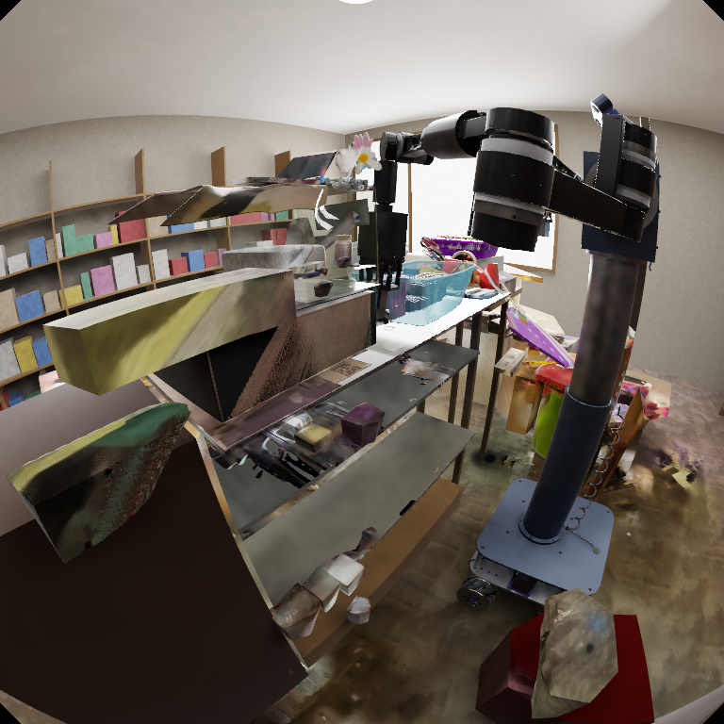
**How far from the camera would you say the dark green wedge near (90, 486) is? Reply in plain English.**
The range from the camera to the dark green wedge near (90, 486) is 8.6 inches.

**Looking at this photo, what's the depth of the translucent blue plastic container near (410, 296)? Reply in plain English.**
Relative to the camera, the translucent blue plastic container near (410, 296) sits at a depth of 28.0 inches.

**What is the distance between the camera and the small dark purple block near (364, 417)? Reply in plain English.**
Along the camera's viewing axis, the small dark purple block near (364, 417) is 29.1 inches out.

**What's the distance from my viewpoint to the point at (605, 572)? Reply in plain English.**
The depth at the point at (605, 572) is 40.7 inches.

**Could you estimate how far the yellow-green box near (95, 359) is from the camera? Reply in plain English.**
The camera sees the yellow-green box near (95, 359) at a depth of 9.9 inches.

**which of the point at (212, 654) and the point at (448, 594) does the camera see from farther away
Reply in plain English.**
Of the point at (212, 654) and the point at (448, 594), the more distant from the viewpoint is the point at (448, 594).

